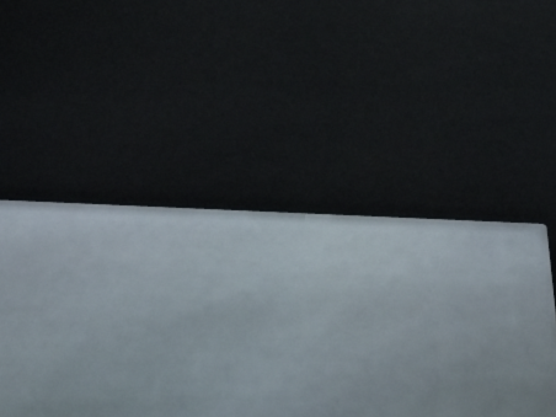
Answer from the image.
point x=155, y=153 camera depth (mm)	157
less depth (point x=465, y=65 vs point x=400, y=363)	point x=400, y=363
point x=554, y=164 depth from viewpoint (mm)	144
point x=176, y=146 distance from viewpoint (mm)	157
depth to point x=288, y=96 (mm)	164
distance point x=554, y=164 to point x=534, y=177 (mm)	6
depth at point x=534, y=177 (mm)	142
